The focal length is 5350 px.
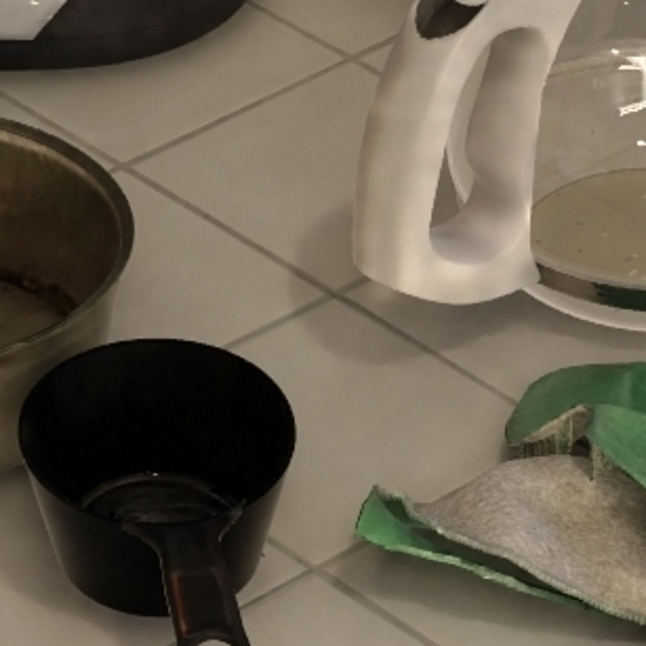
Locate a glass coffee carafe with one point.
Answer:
(628, 62)

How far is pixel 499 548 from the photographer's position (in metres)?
1.66

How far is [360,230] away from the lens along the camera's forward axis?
1.76m

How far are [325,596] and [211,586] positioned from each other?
0.08 m

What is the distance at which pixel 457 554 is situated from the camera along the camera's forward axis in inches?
66.49

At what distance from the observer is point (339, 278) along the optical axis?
6.048ft

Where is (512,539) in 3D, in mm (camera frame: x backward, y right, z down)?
(-1662, 59, 67)

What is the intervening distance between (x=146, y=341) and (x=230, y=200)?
0.17 m

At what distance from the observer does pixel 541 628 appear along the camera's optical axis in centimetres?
167.8

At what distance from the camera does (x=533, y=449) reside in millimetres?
1727

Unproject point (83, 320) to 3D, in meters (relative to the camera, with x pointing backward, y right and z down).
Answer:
(-1.728, -0.077, -0.001)

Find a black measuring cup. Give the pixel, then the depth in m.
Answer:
[163, 491], 1.732 m

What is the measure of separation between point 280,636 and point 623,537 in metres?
0.11

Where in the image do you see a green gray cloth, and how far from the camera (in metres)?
[640, 564], 1.683 metres

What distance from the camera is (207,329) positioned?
1.82 meters

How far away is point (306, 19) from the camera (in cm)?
198.8
